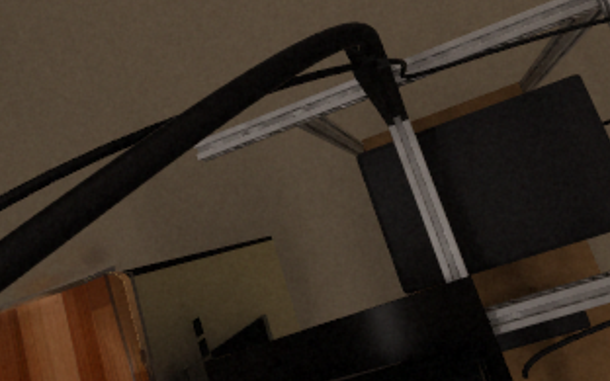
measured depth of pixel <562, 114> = 49.0 cm
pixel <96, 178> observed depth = 15.2 cm
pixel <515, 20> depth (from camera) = 42.9 cm
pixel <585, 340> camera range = 75.7 cm
